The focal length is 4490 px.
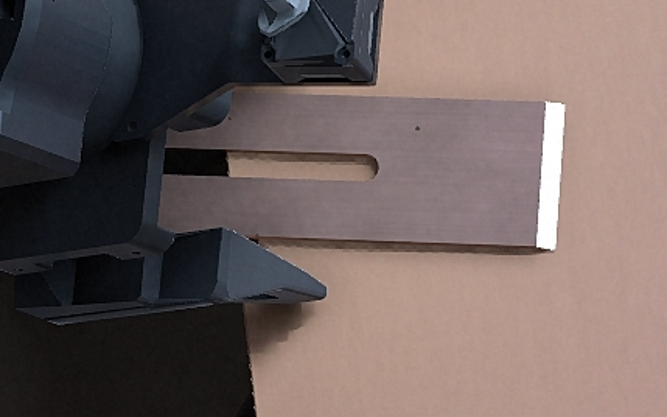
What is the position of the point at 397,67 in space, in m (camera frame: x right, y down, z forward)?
(0.018, -0.041, 1.293)

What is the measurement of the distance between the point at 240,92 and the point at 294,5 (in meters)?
0.161

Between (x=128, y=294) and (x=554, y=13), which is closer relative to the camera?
(x=128, y=294)

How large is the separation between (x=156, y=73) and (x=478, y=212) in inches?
5.13

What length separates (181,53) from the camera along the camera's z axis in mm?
1181

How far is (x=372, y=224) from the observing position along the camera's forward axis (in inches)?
50.31

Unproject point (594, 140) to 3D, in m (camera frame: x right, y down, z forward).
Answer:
(0.074, -0.019, 1.278)

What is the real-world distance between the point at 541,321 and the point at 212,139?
110 mm

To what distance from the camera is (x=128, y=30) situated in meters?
1.190

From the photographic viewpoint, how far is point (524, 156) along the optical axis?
1.277 m

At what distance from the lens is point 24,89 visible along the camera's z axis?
3.796 ft

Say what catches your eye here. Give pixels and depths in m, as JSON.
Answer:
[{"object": "slotted flat blade", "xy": [454, 164], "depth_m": 1.279}]

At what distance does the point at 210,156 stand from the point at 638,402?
0.840 metres

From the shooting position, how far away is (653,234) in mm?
1268

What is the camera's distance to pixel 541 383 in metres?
1.261

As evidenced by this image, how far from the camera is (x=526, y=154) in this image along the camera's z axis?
4.189 ft
